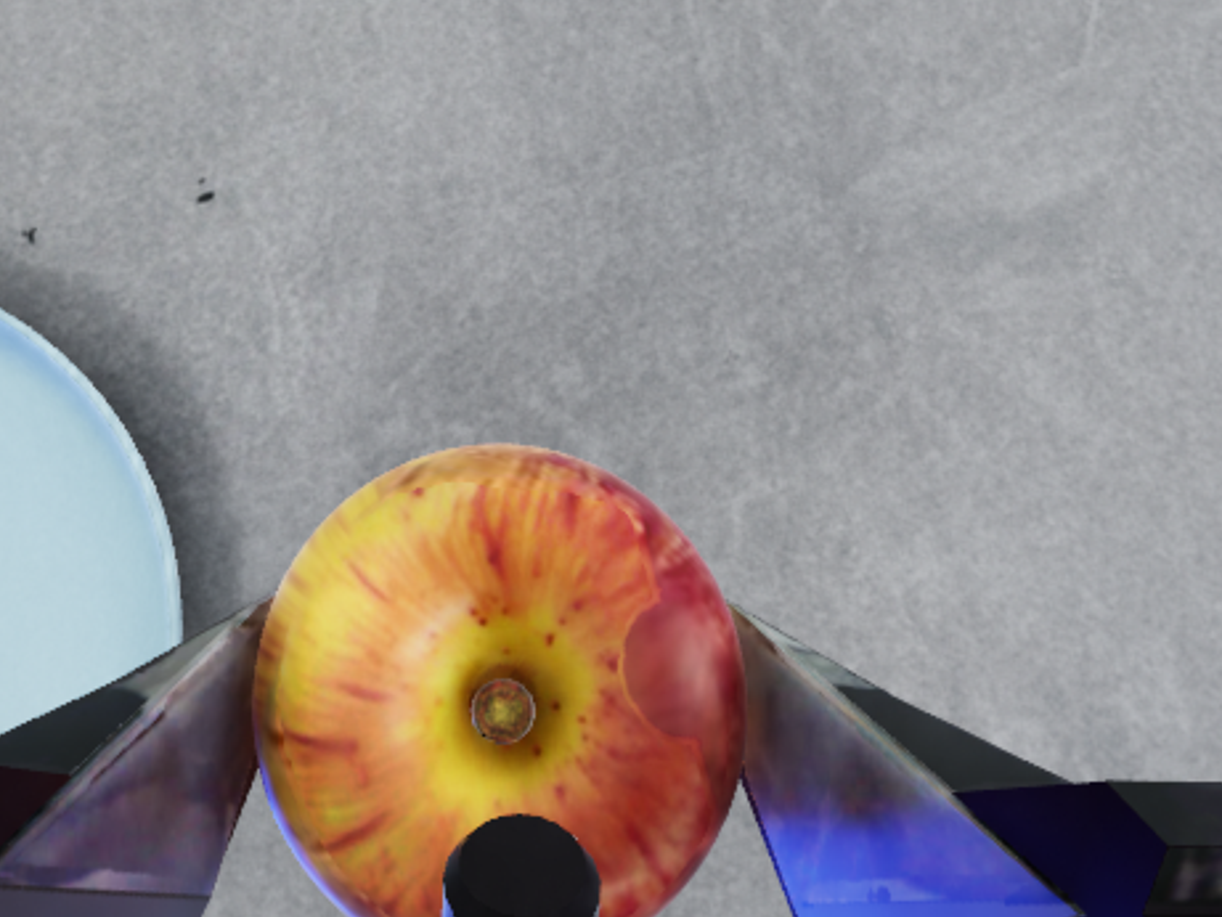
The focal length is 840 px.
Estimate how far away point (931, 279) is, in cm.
25.2
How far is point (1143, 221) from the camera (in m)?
0.255
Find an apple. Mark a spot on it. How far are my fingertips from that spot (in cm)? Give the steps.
Where the fingertips would meet: pixel (500, 628), depth ~ 13.7 cm
Apple: pixel (616, 637), depth ~ 10.6 cm
Forward = object depth - fingertip depth = 10.6 - 13.7 = -3.1 cm
Right of the fingertips ~ 1.4 cm
Down from the fingertips ~ -0.6 cm
Distance = sqrt(forward**2 + right**2 + down**2) = sqrt((-3.1)**2 + 1.4**2 + (-0.6)**2) = 3.5 cm
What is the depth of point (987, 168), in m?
0.257
